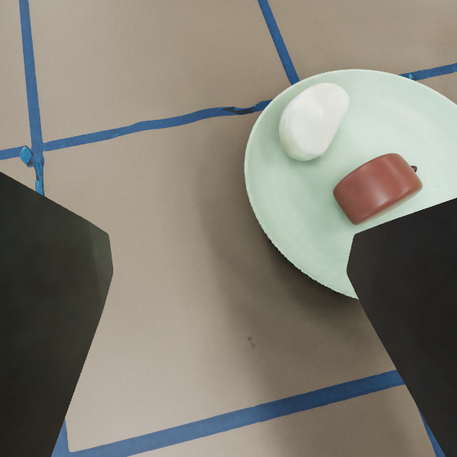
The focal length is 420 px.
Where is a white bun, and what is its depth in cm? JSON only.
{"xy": [320, 116], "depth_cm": 32.2}
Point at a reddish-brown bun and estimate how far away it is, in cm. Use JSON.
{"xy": [398, 184], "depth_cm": 29.7}
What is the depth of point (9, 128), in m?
0.371
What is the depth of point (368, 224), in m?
0.327
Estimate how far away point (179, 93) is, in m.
0.386
